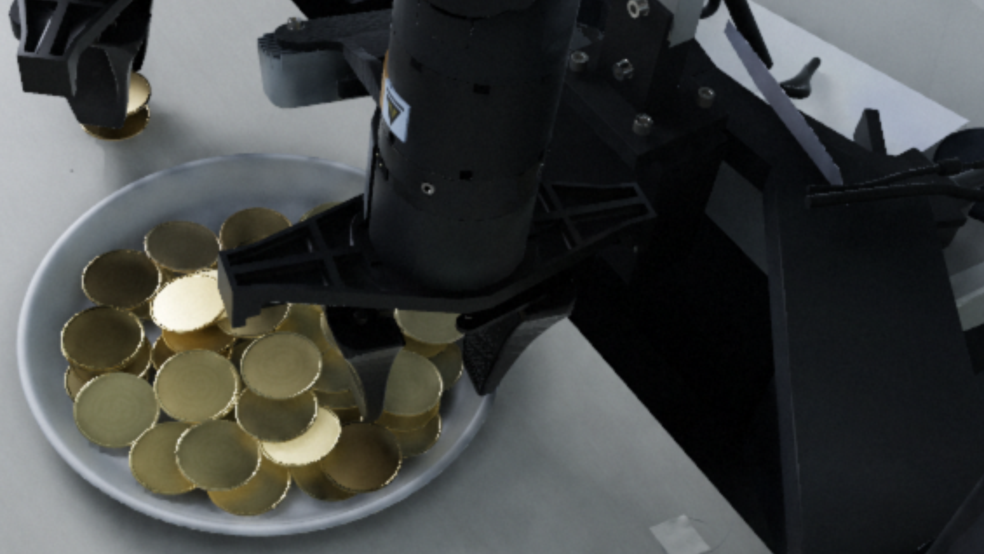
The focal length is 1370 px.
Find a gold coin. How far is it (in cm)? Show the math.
Location: (206, 385)
Edges: (155, 396), (236, 375)
Size in pixels = sqrt((236 - 155)**2 + (396 - 375)**2) = 84 px
Physical size ~ 3.3 cm
Depth = focal length * physical size / size in pixels = 1370 * 3.3 / 84 = 53.8 cm
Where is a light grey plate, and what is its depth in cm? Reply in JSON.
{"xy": [175, 194], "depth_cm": 62.2}
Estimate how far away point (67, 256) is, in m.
0.587
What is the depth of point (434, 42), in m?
0.404
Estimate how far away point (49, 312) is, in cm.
57.3
